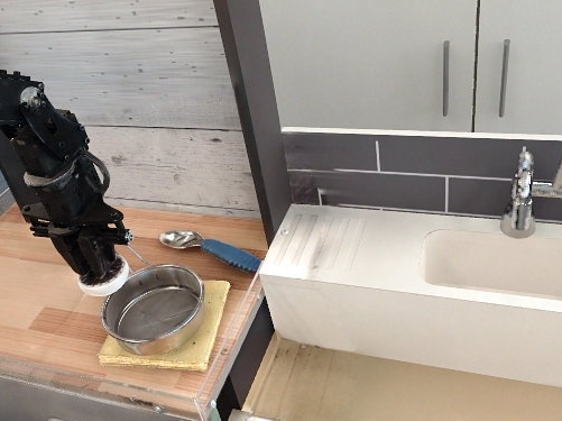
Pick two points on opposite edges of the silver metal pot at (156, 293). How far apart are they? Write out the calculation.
Actual size ≈ 9.6 cm
Edge pixels: (135, 354), (173, 263)
Apparent size = √((173 - 135)² + (354 - 263)²) = 99 px
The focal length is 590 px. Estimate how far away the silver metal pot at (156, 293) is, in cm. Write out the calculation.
Distance from the camera = focal length · actual size / apparent size = 590 · 9.6 / 99 = 57.2 cm
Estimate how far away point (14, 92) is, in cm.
40.5
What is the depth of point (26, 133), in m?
0.44
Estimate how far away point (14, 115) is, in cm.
40.8
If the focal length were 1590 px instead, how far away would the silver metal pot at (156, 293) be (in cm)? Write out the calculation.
Distance from the camera = focal length · actual size / apparent size = 1590 · 9.6 / 99 = 154.2 cm
